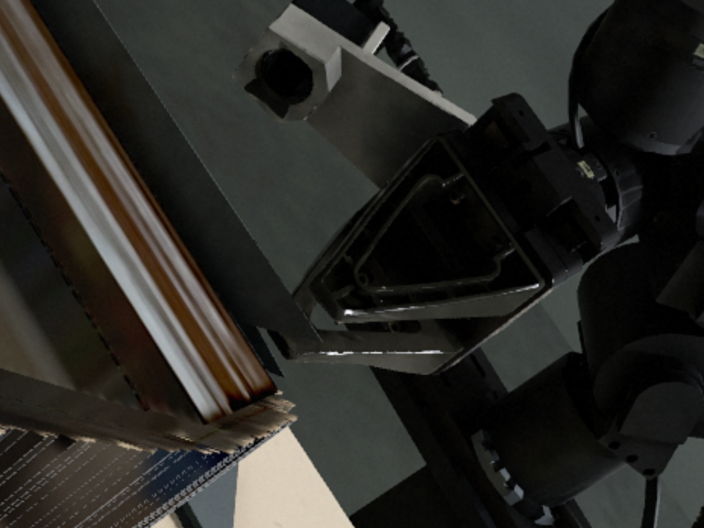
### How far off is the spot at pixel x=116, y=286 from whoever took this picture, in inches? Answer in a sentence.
The camera is 12.7 inches from the spot at pixel x=116, y=286.

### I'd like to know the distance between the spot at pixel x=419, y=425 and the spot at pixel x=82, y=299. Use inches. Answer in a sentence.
It's about 10.7 inches.

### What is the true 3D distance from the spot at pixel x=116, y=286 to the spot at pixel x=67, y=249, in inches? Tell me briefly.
Around 0.8 inches, point to point.

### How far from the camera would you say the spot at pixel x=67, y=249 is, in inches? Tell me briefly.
About 13.0 inches from the camera.

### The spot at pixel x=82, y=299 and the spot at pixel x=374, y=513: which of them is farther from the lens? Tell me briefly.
The spot at pixel x=374, y=513, I'd say.

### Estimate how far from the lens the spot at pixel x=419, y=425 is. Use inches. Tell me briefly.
Roughly 22.3 inches.

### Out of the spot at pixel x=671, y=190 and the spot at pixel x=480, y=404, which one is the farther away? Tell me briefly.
The spot at pixel x=480, y=404, by depth.

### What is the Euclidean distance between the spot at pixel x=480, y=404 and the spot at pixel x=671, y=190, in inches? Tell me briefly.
Roughly 6.7 inches.

